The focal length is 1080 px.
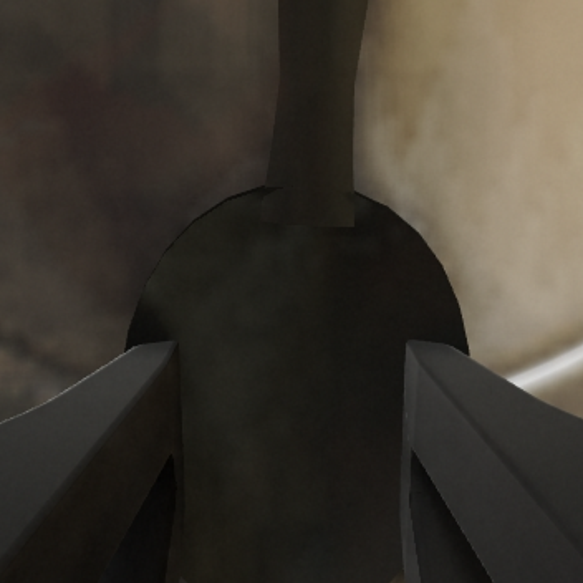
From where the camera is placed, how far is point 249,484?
119mm

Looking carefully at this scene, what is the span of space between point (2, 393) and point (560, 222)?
0.07 metres

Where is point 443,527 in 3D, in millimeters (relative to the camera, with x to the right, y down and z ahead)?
(15, 23, 105)

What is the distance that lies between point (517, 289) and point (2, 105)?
66 millimetres

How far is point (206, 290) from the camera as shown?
0.351ft

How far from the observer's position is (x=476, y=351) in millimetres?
140

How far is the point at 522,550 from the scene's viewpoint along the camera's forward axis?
65mm

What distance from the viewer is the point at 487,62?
121mm

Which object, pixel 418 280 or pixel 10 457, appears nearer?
pixel 10 457

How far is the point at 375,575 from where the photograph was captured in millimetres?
118

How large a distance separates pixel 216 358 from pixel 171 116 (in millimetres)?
28

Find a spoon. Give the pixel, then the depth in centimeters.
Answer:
(305, 287), 10.9 centimeters

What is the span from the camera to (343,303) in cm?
11.0

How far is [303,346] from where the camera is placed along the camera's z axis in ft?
0.37

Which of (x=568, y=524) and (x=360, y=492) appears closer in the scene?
(x=568, y=524)

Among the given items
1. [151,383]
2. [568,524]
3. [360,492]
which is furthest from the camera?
[360,492]

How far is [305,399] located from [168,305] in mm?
20

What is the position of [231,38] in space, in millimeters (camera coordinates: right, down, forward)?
(-7, -27, 116)
